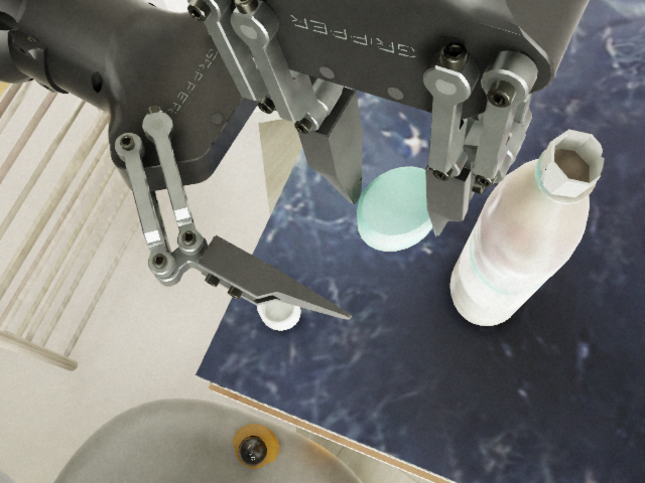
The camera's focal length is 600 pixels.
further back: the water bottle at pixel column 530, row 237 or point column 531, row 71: the water bottle at pixel column 530, row 237
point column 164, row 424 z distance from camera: 0.930 meters
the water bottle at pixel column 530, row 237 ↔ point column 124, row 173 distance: 0.209 meters
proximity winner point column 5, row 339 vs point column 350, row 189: point column 350, row 189
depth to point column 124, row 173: 0.229 meters
